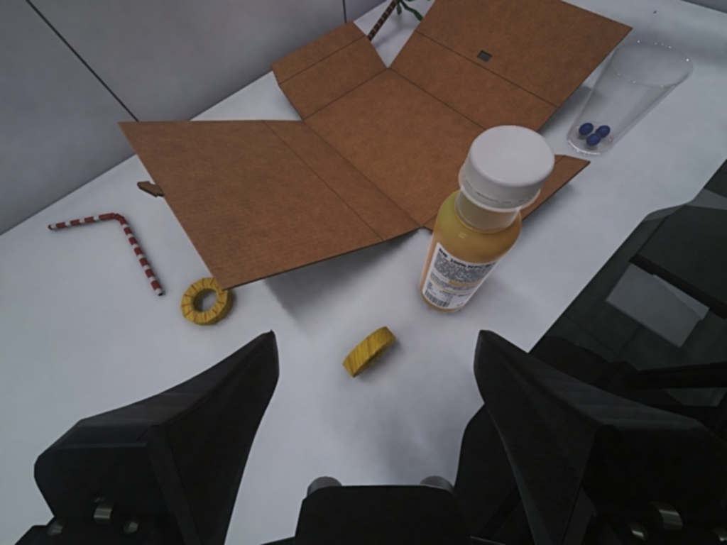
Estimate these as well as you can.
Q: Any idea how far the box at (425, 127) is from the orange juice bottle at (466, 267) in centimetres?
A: Approx. 29.2 cm
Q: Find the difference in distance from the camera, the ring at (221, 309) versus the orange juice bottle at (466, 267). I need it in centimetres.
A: Approx. 11.1 cm
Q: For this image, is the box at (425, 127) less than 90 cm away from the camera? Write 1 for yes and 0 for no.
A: 1
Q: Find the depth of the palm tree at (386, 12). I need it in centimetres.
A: Approx. 46.5 cm
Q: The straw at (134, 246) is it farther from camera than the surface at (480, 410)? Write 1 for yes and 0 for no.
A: 0
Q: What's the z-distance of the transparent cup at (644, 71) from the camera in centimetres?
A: Approx. 31.1 cm
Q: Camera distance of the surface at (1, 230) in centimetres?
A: Approx. 38.8 cm
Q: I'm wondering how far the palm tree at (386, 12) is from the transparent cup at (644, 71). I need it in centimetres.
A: Approx. 37.7 cm
